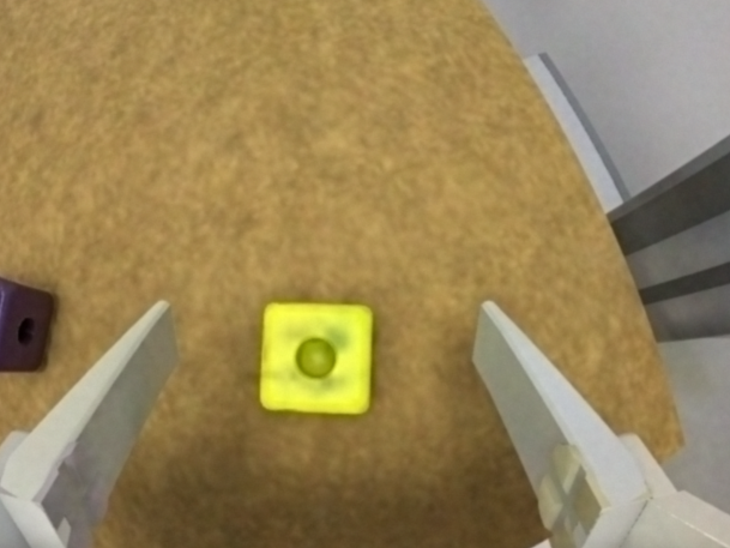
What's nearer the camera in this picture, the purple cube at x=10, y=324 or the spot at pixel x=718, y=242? the purple cube at x=10, y=324
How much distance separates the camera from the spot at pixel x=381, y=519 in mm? 161 mm
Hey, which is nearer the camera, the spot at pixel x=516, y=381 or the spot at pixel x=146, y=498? the spot at pixel x=516, y=381
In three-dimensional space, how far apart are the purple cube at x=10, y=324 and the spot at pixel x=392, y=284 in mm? 146 mm
